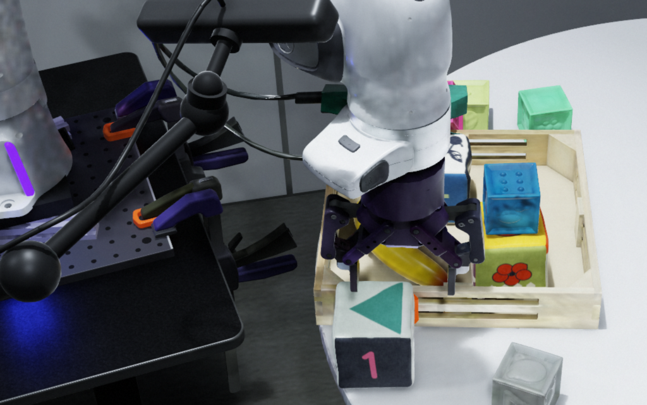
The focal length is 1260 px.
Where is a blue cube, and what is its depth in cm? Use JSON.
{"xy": [508, 200], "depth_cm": 130.1}
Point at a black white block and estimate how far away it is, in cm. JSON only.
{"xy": [361, 319], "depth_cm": 125.5}
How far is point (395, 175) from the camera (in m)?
1.059
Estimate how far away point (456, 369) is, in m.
1.305
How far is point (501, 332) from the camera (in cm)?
134.1
